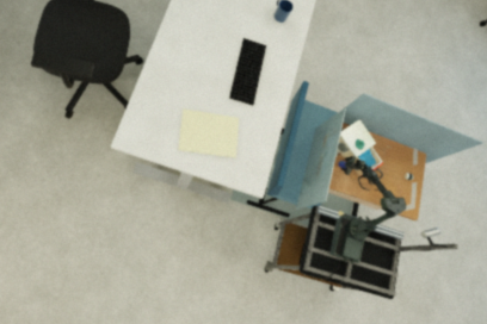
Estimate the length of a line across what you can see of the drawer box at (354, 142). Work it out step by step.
Actual span ≈ 15.4 cm
Endpoints: (345, 128), (361, 153)
Apparent span = √((361 − 345)² + (153 − 128)²) = 30 px
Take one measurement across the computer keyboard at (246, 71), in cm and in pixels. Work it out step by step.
Actual span ≈ 12.6 cm
Endpoints: (236, 69), (260, 74)
Apparent span = √((260 − 236)² + (74 − 69)²) = 25 px
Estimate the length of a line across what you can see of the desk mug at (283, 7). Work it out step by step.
Actual span ≈ 11.7 cm
Endpoints: (280, 22), (286, 0)
Apparent span = √((286 − 280)² + (22 − 0)²) = 23 px
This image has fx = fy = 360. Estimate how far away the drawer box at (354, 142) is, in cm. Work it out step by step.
Depth = focal length × actual span ÷ apparent span = 360 × 15.4 ÷ 30 = 184.8 cm
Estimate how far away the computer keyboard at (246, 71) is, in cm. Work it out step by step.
Depth = focal length × actual span ÷ apparent span = 360 × 12.6 ÷ 25 = 181.4 cm
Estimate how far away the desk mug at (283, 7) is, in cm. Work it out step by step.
Depth = focal length × actual span ÷ apparent span = 360 × 11.7 ÷ 23 = 183.1 cm
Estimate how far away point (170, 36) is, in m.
1.834
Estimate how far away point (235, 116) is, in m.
1.822
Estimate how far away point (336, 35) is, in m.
2.996
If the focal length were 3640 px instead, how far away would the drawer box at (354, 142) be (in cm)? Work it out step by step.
Depth = focal length × actual span ÷ apparent span = 3640 × 15.4 ÷ 30 = 1868.5 cm
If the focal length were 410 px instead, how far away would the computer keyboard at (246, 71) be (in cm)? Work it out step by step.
Depth = focal length × actual span ÷ apparent span = 410 × 12.6 ÷ 25 = 206.6 cm
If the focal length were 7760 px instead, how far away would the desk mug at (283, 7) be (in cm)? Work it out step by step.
Depth = focal length × actual span ÷ apparent span = 7760 × 11.7 ÷ 23 = 3947.5 cm
